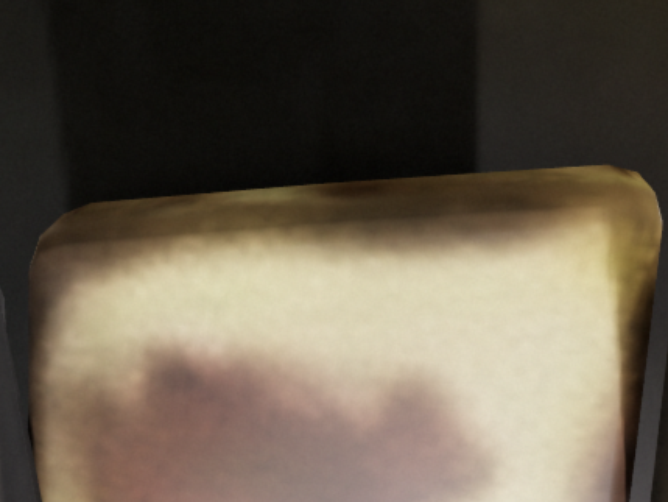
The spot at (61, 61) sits 10.0 cm from the camera.
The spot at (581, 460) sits 6.6 cm from the camera.
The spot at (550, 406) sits 6.5 cm from the camera.
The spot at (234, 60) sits 10.0 cm from the camera.
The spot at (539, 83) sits 10.1 cm from the camera.
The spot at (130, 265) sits 6.2 cm from the camera.
